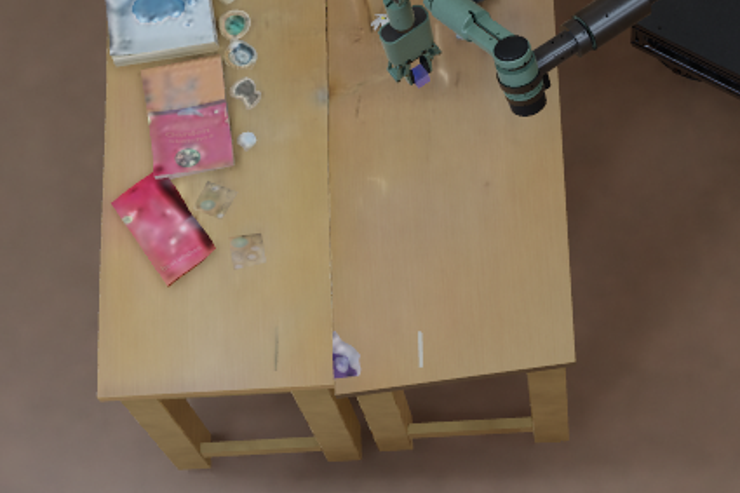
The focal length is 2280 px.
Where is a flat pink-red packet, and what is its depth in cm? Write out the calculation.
Position in the image: (150, 204)
Edges: (135, 184), (193, 268)
Apparent size = sqrt((193 - 135)**2 + (268 - 184)**2) = 102 px
Real size ~ 20.7 cm
Distance from the camera = focal length * real size / apparent size = 2280 * 20.7 / 102 = 462.7 cm
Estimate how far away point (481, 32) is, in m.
3.881
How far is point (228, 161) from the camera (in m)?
4.385
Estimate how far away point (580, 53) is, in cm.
389.9
